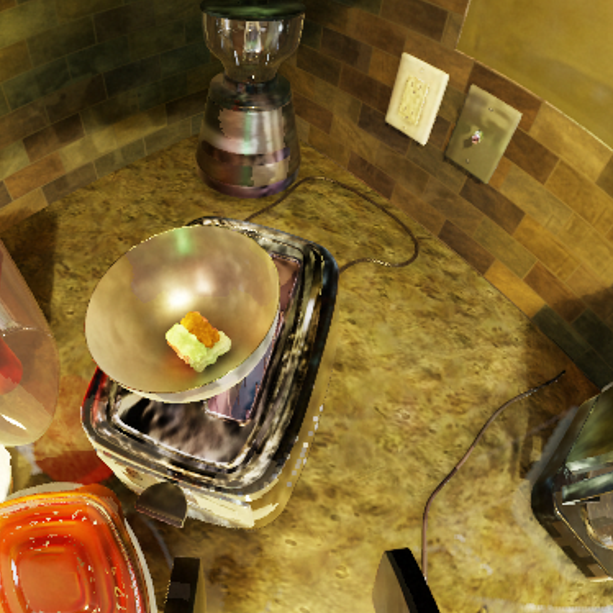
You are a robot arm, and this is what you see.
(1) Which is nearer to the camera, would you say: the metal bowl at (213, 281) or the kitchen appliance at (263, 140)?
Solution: the metal bowl
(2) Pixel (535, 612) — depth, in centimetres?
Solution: 34.3cm
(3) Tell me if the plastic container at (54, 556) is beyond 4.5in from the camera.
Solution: yep
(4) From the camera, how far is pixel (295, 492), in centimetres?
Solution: 40.2cm
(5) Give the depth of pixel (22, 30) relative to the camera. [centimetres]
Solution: 34.1cm
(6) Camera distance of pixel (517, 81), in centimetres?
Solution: 39.8cm
